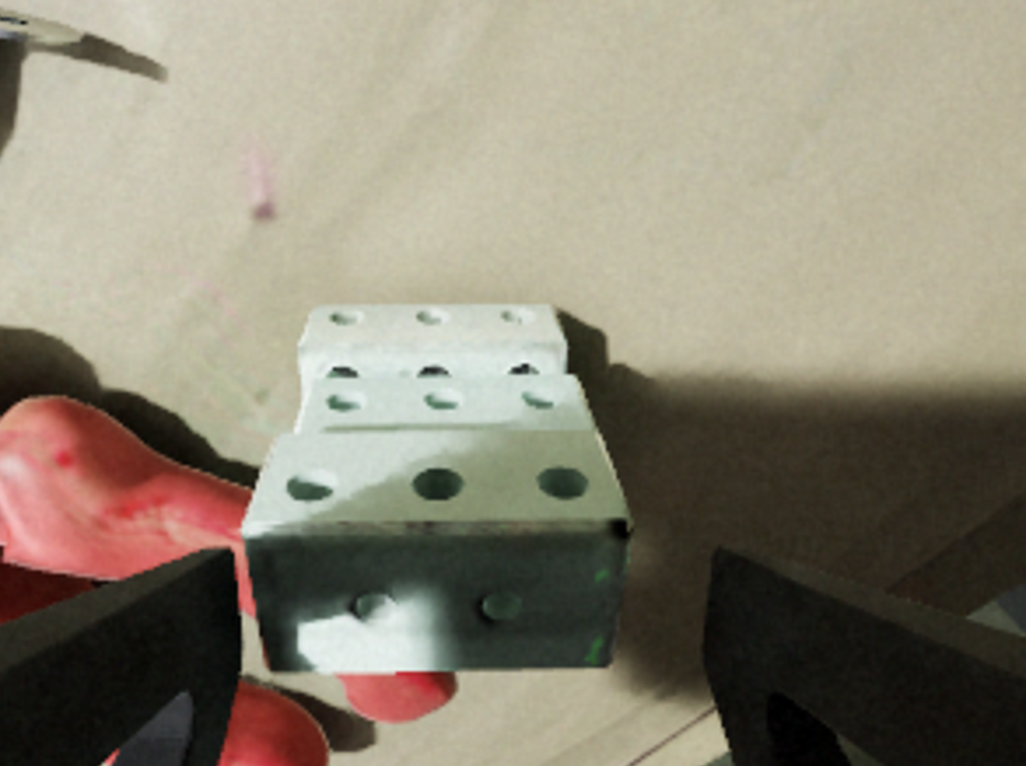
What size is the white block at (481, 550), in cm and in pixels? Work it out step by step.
Physical size ≈ 3.7 cm
Edges: (245, 554), (629, 548)
Apparent size = √((629 - 245)² + (554 - 548)²) = 384 px
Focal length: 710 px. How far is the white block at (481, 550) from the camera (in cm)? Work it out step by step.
Distance from the camera = focal length · physical size / apparent size = 710 · 3.7 / 384 = 6.8 cm
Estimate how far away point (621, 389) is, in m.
0.12
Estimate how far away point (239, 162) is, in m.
0.10
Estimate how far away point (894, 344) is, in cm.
11.5
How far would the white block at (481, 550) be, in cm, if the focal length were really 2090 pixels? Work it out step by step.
Distance from the camera = focal length · physical size / apparent size = 2090 · 3.7 / 384 = 20.1 cm
